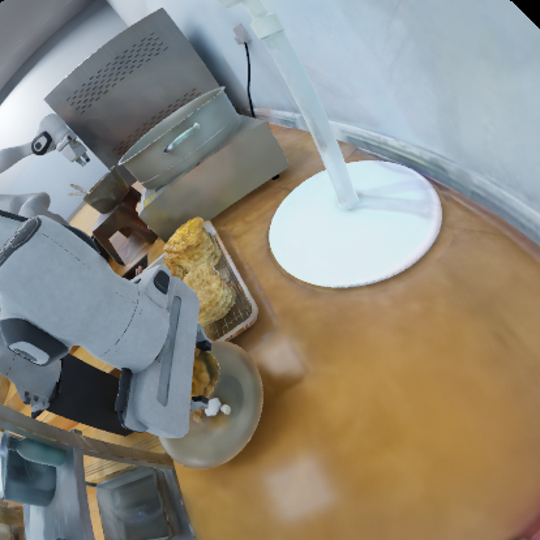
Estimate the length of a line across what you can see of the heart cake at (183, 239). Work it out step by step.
True size ≈ 11.2 cm
Edge pixels: (168, 252), (203, 224)
Apparent size = √((203 - 168)² + (252 - 224)²) = 45 px
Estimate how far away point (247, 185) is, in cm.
74.2
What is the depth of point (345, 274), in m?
0.446
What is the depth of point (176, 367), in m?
0.286
